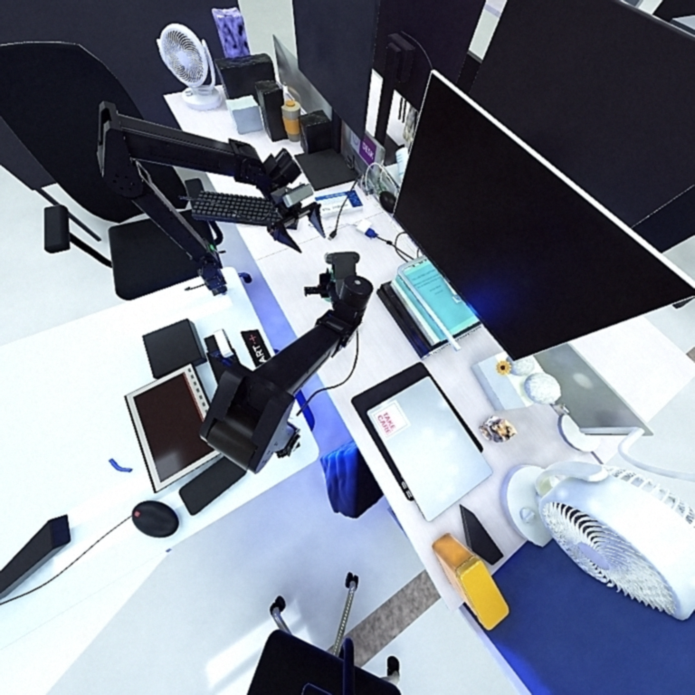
Point (332, 433) closer than the screen at (177, 394)? No.
Does the black book at (399, 305) fall at a range of less than 100 cm from the camera? Yes.
Of the two, the black slab at (219, 478) and the monitor at (547, 246), which one is farther back? black slab
does the camera sit more than 31 cm from point (48, 646) Yes.
Looking at this photo, what's the depth of the white fan at (658, 546), in cm? 35.0
Between the orange container at (449, 556) and the monitor at (547, 246), how far is it, in cm? 66.0
Who's closer to the camera, point (381, 618) or the laptop at (406, 423)? laptop at (406, 423)
